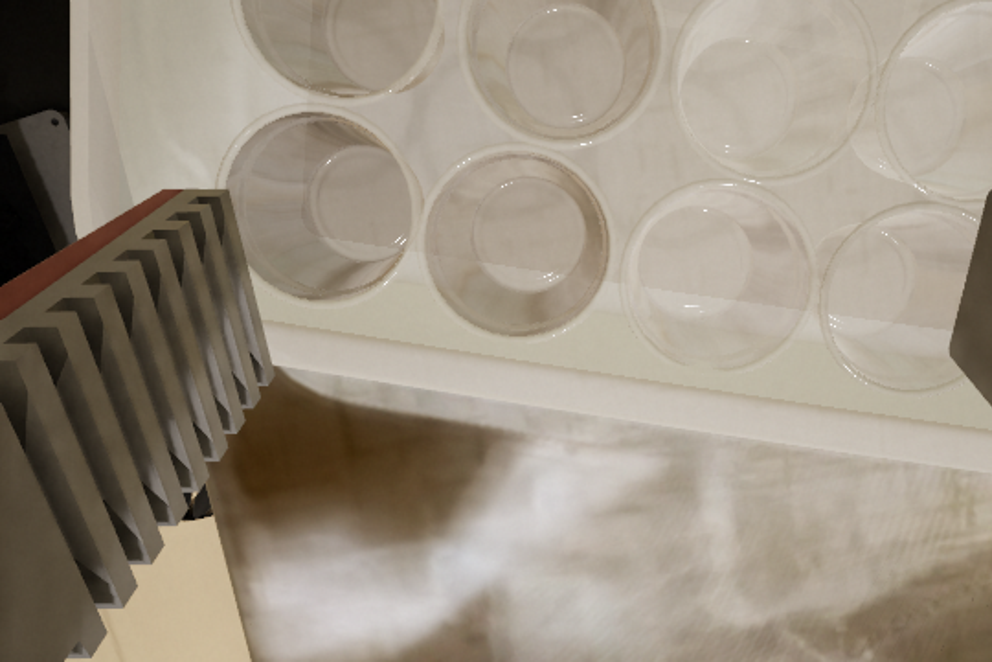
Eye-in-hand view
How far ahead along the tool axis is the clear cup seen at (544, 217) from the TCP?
126 mm.

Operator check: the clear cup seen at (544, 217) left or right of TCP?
Left.

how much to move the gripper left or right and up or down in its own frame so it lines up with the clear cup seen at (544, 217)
13 mm left; 41 mm down.

